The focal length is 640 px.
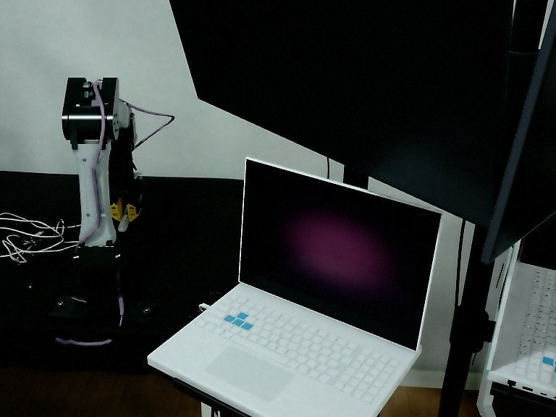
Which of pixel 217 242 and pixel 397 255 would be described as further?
pixel 217 242

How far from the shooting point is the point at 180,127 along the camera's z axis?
5.865ft

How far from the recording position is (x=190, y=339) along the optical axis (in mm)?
1055

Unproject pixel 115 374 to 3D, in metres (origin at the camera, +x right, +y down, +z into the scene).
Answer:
(-0.550, 0.563, 2.178)

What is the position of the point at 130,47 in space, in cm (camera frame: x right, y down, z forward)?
(-38.8, -42.4, 169.2)

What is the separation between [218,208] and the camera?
1694 millimetres

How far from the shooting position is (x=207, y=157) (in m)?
1.824

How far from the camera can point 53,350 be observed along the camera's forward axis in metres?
1.266

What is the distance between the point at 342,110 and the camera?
900 millimetres

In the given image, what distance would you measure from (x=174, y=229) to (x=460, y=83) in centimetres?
100.0

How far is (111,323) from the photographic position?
4.104 ft

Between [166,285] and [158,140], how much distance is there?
0.572 meters

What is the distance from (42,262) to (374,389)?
2.771 ft

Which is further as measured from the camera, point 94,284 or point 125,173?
point 125,173

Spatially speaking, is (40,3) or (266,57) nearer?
(266,57)

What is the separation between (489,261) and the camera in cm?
76.8

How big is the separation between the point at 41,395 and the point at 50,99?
96.9 cm
